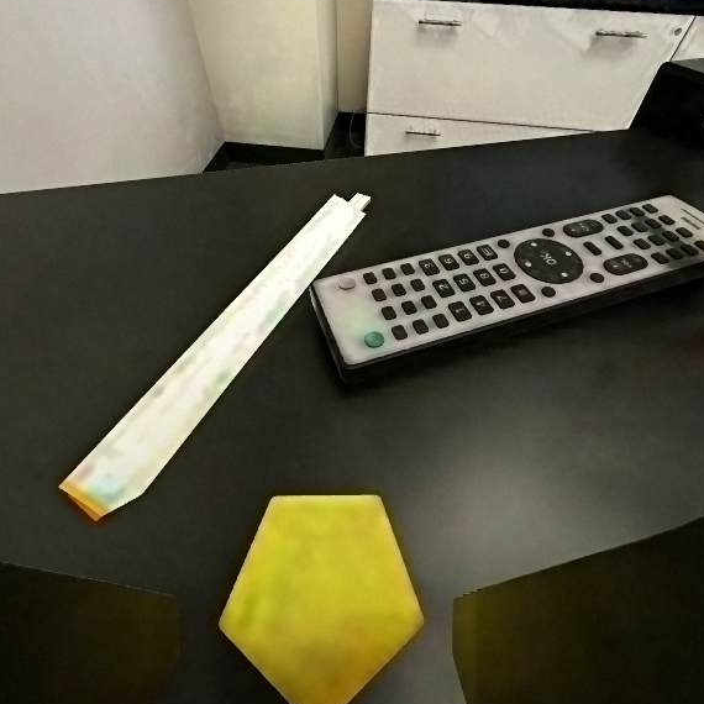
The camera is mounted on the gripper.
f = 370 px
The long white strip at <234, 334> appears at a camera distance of 16.0 cm.
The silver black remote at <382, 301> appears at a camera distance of 15.1 cm.
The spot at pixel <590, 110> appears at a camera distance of 122.8 cm.
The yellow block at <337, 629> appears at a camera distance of 7.5 cm.
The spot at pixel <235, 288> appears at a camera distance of 18.4 cm.
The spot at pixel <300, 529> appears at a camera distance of 8.5 cm.
